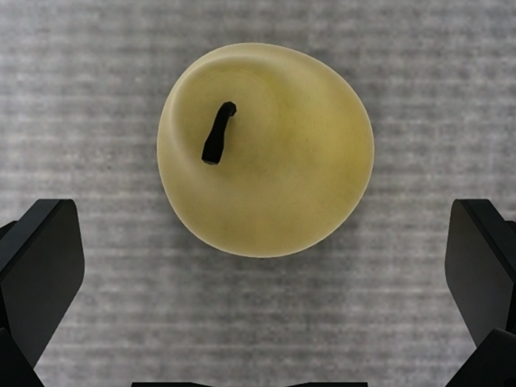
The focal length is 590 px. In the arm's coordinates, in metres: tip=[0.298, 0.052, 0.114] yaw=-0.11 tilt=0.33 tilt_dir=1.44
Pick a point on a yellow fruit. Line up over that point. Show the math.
Yellow fruit: at (246, 178)
Where the gripper would land: (267, 208)
Gap right in the picture ≈ -0.005 m
Gap up in the picture ≈ 0.010 m
Picture right, in the arm's axes = (cos(yaw), sin(yaw)) = (cos(-0.11), sin(-0.11)) = (0.994, -0.110)
Picture up, in the arm's axes = (-sin(yaw), cos(yaw)) = (0.110, 0.994)
Move = gap right × picture right + gap up × picture up = -0.005 × (0.994, -0.110) + 0.010 × (0.110, 0.994) = (-0.004, 0.010) m
Goal = tip + move = (0.298, 0.052) + (-0.004, 0.010) = (0.294, 0.062) m
Length of the move = √((-0.004)² + 0.010²) = 0.011 m
Lined up already (within 0.02 m)? 0.011 < 0.02, so yes
